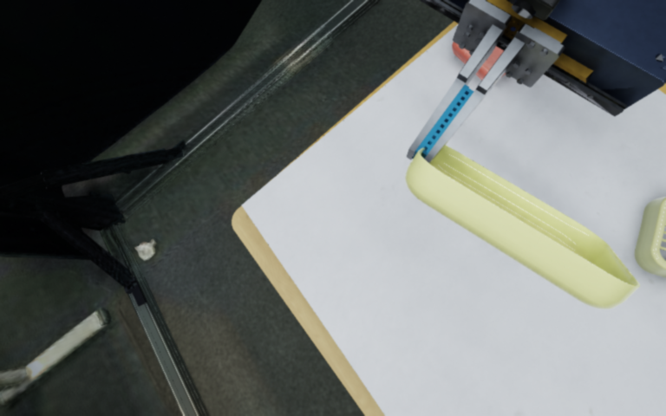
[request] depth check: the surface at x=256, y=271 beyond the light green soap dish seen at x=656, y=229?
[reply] Yes
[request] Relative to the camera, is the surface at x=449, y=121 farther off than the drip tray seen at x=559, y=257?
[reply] Yes
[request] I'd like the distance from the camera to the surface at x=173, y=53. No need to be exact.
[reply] 1.34 m
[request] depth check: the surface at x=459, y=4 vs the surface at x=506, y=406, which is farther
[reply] The surface at x=506, y=406
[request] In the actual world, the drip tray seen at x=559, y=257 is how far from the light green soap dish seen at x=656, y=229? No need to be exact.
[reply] 0.33 m
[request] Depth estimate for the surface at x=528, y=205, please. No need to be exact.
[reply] 0.25 m
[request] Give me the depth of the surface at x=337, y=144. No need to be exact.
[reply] 0.55 m
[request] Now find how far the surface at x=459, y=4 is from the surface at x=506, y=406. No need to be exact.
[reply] 0.41 m
